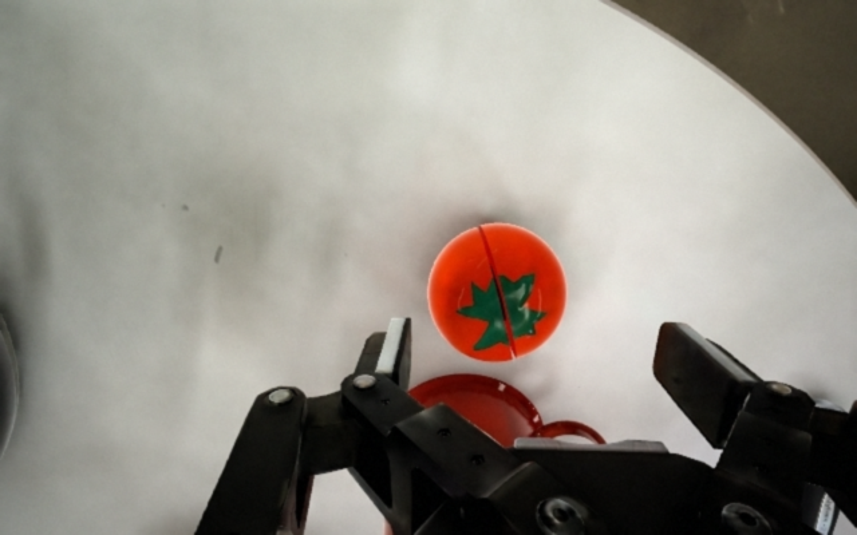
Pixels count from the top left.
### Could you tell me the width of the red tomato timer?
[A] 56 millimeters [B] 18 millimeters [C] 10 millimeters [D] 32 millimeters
[A]

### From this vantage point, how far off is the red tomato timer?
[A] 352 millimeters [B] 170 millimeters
[B]

